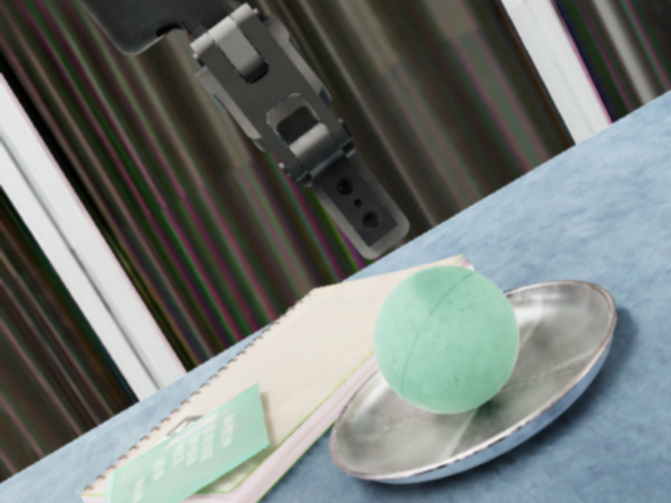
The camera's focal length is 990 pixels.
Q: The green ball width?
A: 60 millimeters
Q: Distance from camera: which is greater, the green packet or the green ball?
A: the green packet
